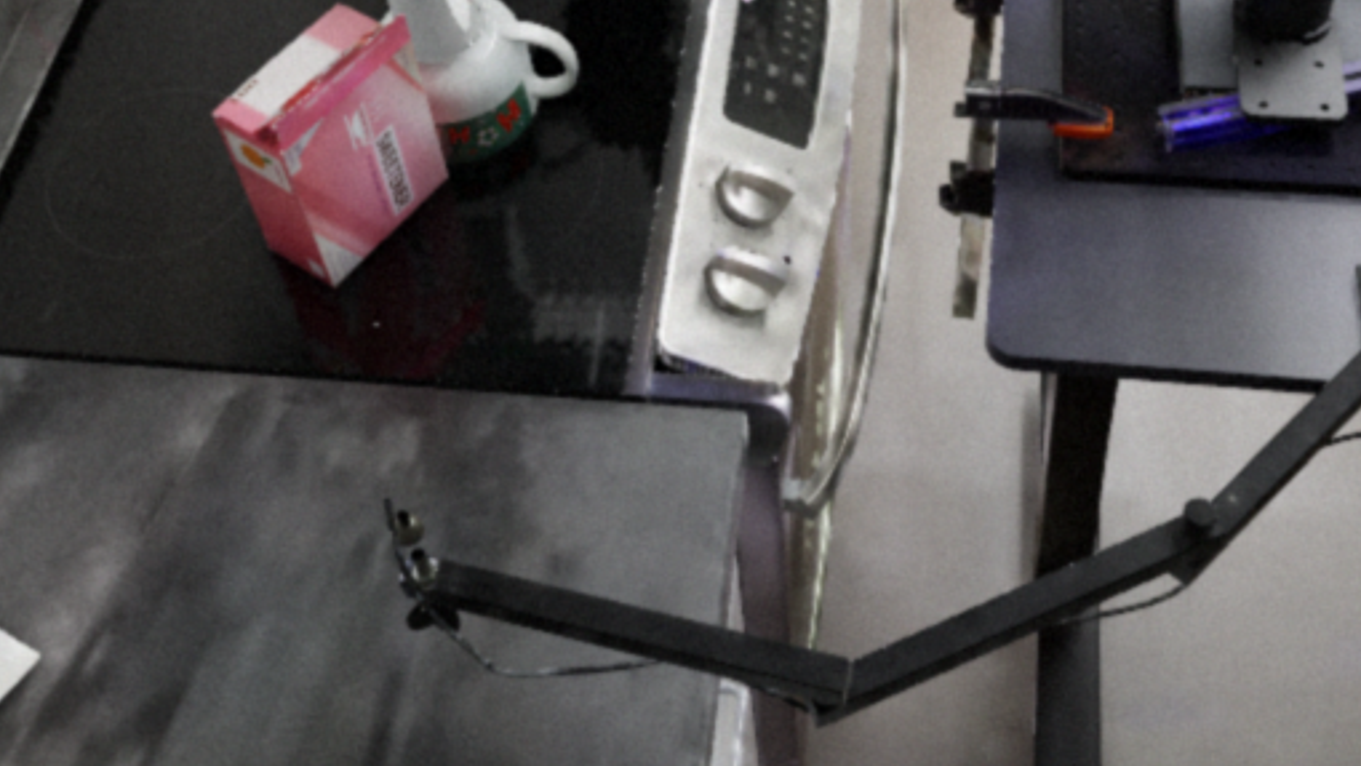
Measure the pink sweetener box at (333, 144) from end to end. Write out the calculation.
Actual size ≈ 15.5 cm
Edge pixels: (256, 214), (418, 70)
Size in the image = √((418 − 256)² + (214 − 70)²) = 217 px
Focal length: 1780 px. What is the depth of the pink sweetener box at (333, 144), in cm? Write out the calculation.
Distance from the camera = focal length × actual size / size in the image = 1780 × 15.5 / 217 = 127.1 cm
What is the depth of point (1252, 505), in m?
1.009
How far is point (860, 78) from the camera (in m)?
2.583
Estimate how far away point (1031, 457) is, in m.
2.153
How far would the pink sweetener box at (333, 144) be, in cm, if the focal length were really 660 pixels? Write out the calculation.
Distance from the camera = focal length × actual size / size in the image = 660 × 15.5 / 217 = 47.1 cm
